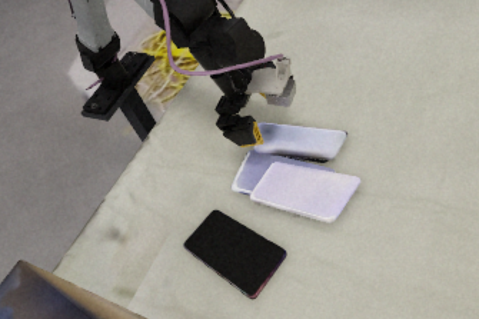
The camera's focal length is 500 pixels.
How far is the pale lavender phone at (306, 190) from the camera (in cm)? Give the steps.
Real size ~ 16.0 cm
Opposite edges: (260, 179), (348, 201)
Size in the image = sqrt((348 - 260)**2 + (201 - 179)**2) = 91 px
Distance from the camera = focal length * real size / size in the image = 500 * 16.0 / 91 = 87.9 cm
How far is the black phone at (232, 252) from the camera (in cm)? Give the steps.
Real size ~ 9.2 cm
Opposite edges: (217, 274), (251, 228)
Size in the image = sqrt((251 - 217)**2 + (274 - 228)**2) = 57 px
Distance from the camera = focal length * real size / size in the image = 500 * 9.2 / 57 = 80.7 cm
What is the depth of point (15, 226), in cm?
163.8
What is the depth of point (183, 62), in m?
1.960
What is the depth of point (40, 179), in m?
1.751
